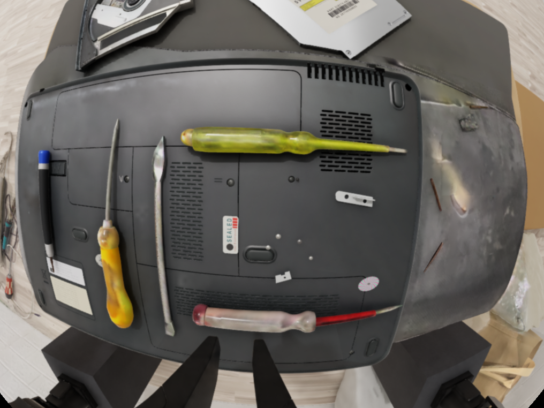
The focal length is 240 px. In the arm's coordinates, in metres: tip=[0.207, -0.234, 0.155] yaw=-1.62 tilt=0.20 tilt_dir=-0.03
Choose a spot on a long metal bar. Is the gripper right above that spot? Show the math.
Long metal bar: at (170, 331)
Where the gripper would land: (249, 284)
Gap right in the image ~ -0.063 m
Gap up in the image ~ -0.046 m
Image right, in the arm's axes = (cos(yaw), sin(yaw)) = (cos(-1.62), sin(-1.62)) = (-0.049, -0.999)
Image up, in the arm's axes = (-sin(yaw), cos(yaw)) = (0.999, -0.049)
Move = gap right * image right + gap up * image up = -0.063 * (-0.049, -0.999) + (-0.046) * (0.999, -0.049) = (-0.043, 0.065) m
New position = tip + move = (0.207, -0.234) + (-0.043, 0.065) = (0.164, -0.169) m
Distance to move = sqrt((-0.043)**2 + 0.065**2) = 0.078 m
Lined up (within 0.02 m)? 0.078 >= 0.02, so no
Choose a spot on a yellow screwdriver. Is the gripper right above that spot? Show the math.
Yellow screwdriver: at (111, 265)
Where the gripper would land: (249, 284)
Gap right in the image ~ -0.097 m
Gap up in the image ~ 0.010 m
Image right, in the arm's axes = (cos(yaw), sin(yaw)) = (cos(-1.62), sin(-1.62)) = (-0.049, -0.999)
Image up, in the arm's axes = (-sin(yaw), cos(yaw)) = (0.999, -0.049)
Move = gap right * image right + gap up * image up = -0.097 * (-0.049, -0.999) + 0.010 * (0.999, -0.049) = (0.015, 0.096) m
New position = tip + move = (0.207, -0.234) + (0.015, 0.096) = (0.222, -0.138) m
Distance to move = sqrt(0.015**2 + 0.096**2) = 0.097 m
Lined up (within 0.02 m)? 0.097 >= 0.02, so no
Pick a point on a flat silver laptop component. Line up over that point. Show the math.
Flat silver laptop component: at (327, 5)
Where the gripper would land: (249, 284)
Gap right in the image ~ 0.068 m
Gap up in the image ~ 0.234 m
Image right, in the arm's axes = (cos(yaw), sin(yaw)) = (cos(-1.62), sin(-1.62)) = (-0.049, -0.999)
Image up, in the arm's axes = (-sin(yaw), cos(yaw)) = (0.999, -0.049)
Move = gap right * image right + gap up * image up = 0.068 * (-0.049, -0.999) + 0.234 * (0.999, -0.049) = (0.230, -0.079) m
New position = tip + move = (0.207, -0.234) + (0.230, -0.079) = (0.437, -0.313) m
Distance to move = sqrt(0.230**2 + (-0.079)**2) = 0.243 m
Lined up before moving (within 0.02 m)? 0.243 >= 0.02, so no
